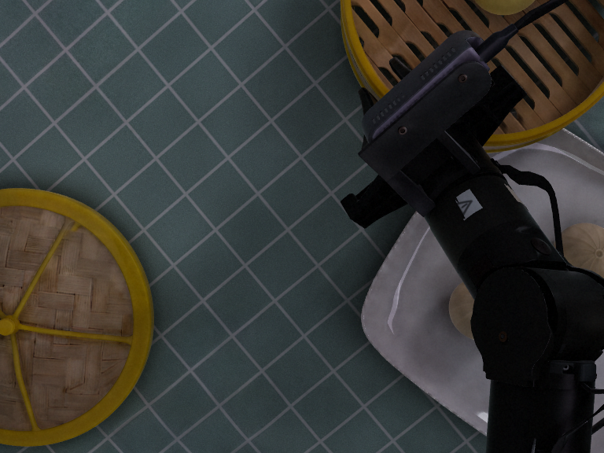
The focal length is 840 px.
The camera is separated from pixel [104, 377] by 71 centimetres.
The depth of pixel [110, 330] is 70 centimetres.
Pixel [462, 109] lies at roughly 49 centimetres from the camera.
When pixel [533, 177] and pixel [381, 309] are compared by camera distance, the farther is pixel [381, 309].
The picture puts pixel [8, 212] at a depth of 70 centimetres.
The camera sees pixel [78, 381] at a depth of 71 centimetres.
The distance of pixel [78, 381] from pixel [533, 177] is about 41 centimetres.
